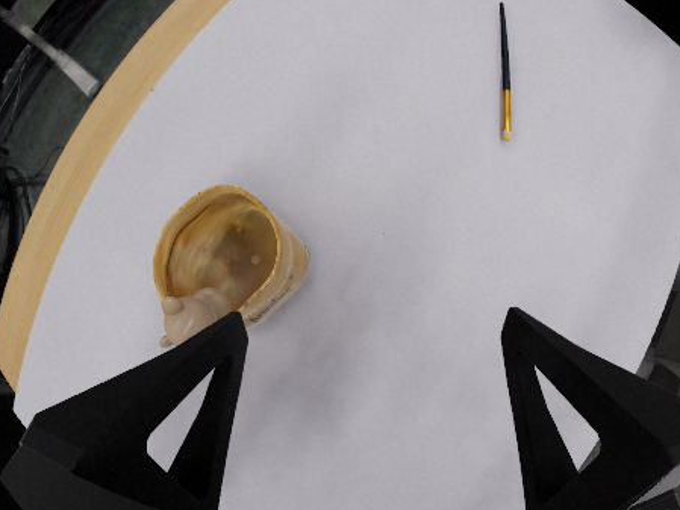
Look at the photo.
> what depth is the black brush seen at (x=503, y=65) at
(1) 23.7 centimeters (2) 12.3 centimeters
1
> What's the camera's distance to the point at (x=174, y=495)?
(1) 9.9 centimeters (2) 6.7 centimeters
2
> I want to know how far the yellow holder seen at (x=252, y=262) is from the camera.
(1) 24.4 centimeters (2) 16.7 centimeters
1
